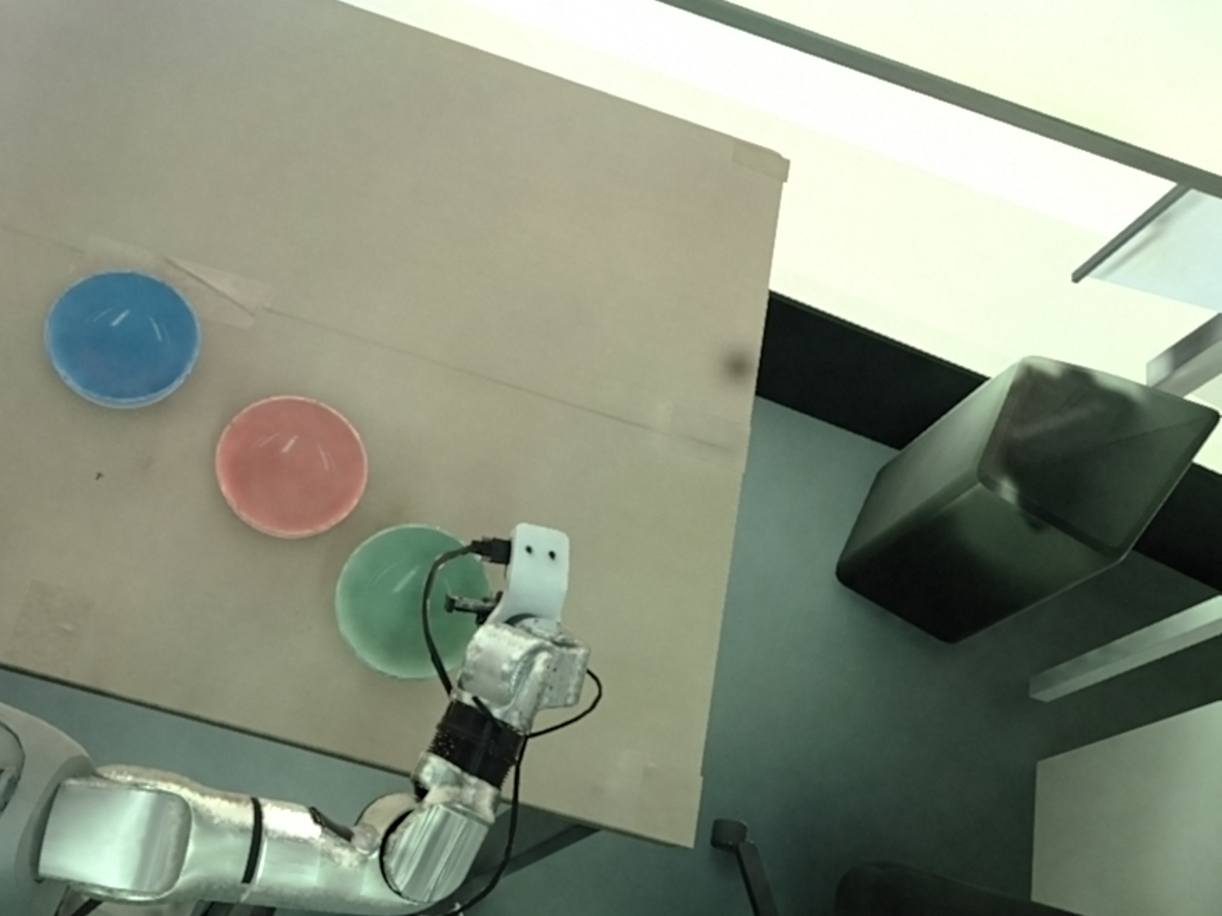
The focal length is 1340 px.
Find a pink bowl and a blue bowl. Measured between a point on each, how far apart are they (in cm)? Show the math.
Pink bowl: at (296, 486), depth ≈ 123.8 cm
Blue bowl: at (104, 354), depth ≈ 124.2 cm
Offset in the image plane ≈ 21.7 cm
Depth offset = 124.2 - 123.8 = 0.4 cm
Straight-line distance = √(offset in the image plane² + depth offset²) = √(21.7² + 0.4²) = 21.7 cm
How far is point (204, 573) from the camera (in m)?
1.189
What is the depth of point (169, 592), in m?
1.174
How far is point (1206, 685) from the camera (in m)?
2.345
